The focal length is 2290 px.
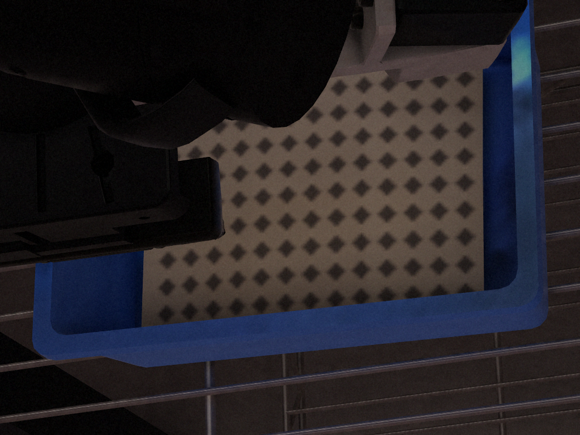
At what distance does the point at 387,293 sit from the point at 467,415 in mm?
48

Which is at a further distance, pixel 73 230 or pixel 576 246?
pixel 576 246

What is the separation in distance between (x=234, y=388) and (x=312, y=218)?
66mm

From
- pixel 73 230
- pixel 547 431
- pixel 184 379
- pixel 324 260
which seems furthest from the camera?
pixel 184 379

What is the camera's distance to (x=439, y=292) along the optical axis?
0.751m

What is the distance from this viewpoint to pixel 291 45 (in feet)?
1.399

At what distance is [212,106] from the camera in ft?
1.358

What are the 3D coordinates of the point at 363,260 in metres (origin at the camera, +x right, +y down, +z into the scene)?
(0.025, 0.014, 0.760)

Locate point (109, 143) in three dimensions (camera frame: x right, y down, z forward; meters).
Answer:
(-0.041, -0.017, 0.523)

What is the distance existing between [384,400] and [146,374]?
285 mm

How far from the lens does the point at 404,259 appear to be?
2.483 feet

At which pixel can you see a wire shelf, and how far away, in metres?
(311, 376), 0.776 metres

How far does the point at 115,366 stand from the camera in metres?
1.468

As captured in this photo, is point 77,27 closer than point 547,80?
Yes

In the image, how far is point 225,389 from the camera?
2.579 ft

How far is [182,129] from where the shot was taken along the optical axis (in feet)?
1.374

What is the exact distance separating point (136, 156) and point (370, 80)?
0.890ft

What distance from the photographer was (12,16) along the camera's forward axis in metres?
0.423
